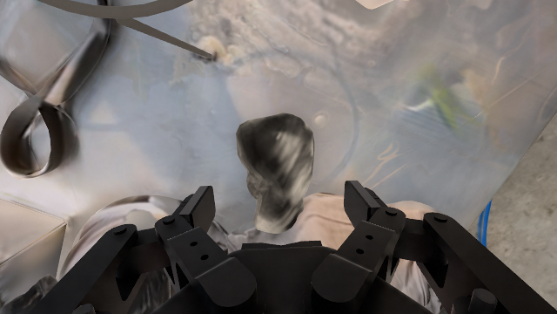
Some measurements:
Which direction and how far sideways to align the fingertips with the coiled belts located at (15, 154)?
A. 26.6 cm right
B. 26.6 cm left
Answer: B
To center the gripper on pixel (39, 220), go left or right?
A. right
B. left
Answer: B
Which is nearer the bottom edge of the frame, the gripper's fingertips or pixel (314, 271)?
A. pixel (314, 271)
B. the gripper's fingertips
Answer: A
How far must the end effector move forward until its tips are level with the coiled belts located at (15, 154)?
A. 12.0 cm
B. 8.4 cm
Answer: B
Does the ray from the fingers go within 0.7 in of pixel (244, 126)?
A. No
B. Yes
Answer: A
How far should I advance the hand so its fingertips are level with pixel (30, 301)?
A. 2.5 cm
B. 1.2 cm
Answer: A
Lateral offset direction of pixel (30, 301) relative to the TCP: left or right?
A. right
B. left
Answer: B
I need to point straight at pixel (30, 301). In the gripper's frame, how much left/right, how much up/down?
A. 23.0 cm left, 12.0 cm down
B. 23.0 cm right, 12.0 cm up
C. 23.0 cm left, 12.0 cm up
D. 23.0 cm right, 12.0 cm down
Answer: A
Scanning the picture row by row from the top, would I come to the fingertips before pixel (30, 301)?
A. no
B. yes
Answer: B
